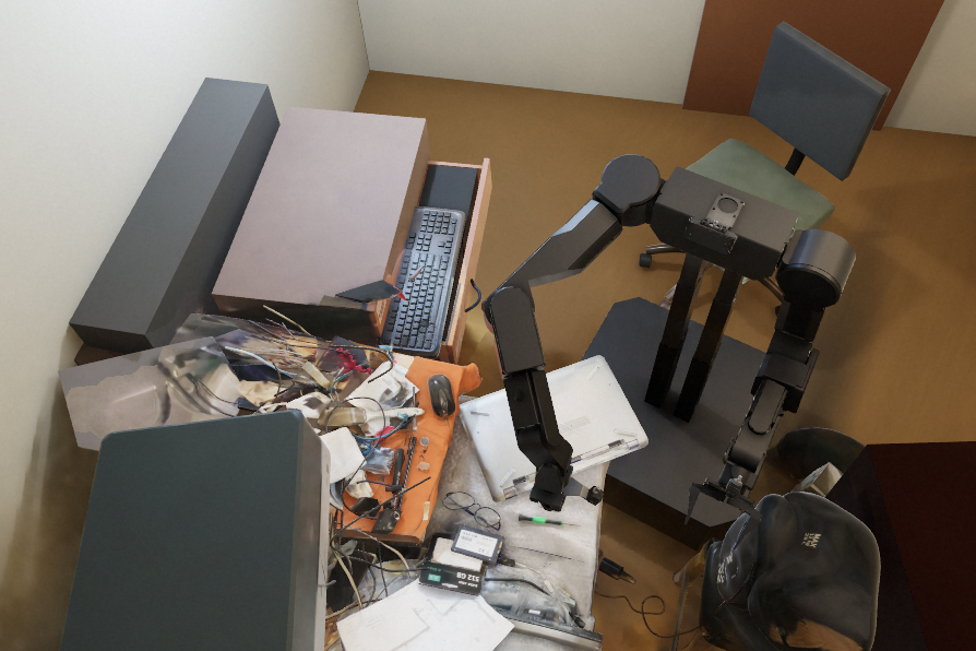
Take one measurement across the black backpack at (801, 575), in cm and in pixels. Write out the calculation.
Actual size ≈ 36.4 cm
Opposite edges: (718, 569), (879, 582)
Size in pixels = √((879 - 718)² + (582 - 569)²) = 162 px
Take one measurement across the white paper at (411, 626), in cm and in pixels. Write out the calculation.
Actual size ≈ 34.0 cm
Opposite edges: (337, 626), (513, 626)
Size in pixels = 513 - 337 = 176 px
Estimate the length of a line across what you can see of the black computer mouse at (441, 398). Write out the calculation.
Actual size ≈ 9.9 cm
Opposite edges: (437, 373), (445, 417)
Size in pixels = √((445 - 437)² + (417 - 373)²) = 45 px
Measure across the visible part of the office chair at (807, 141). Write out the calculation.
Actual size ≈ 39.4 cm
Opposite edges: (751, 106), (852, 170)
Size in pixels = √((852 - 751)² + (170 - 106)²) = 120 px
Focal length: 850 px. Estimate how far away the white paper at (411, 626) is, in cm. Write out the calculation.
Depth = focal length × actual size / size in pixels = 850 × 34.0 / 176 = 164.2 cm
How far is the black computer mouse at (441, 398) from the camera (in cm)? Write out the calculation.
Depth = focal length × actual size / size in pixels = 850 × 9.9 / 45 = 187.0 cm
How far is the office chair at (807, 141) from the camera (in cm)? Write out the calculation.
Depth = focal length × actual size / size in pixels = 850 × 39.4 / 120 = 279.1 cm
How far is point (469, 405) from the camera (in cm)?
198.3
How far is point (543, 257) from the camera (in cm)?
170.7
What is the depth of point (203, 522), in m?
1.424
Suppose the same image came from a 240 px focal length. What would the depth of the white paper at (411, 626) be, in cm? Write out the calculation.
Depth = focal length × actual size / size in pixels = 240 × 34.0 / 176 = 46.4 cm
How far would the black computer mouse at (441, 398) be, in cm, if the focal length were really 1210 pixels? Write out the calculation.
Depth = focal length × actual size / size in pixels = 1210 × 9.9 / 45 = 266.2 cm
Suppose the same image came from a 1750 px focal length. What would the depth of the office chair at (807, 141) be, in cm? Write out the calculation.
Depth = focal length × actual size / size in pixels = 1750 × 39.4 / 120 = 574.6 cm
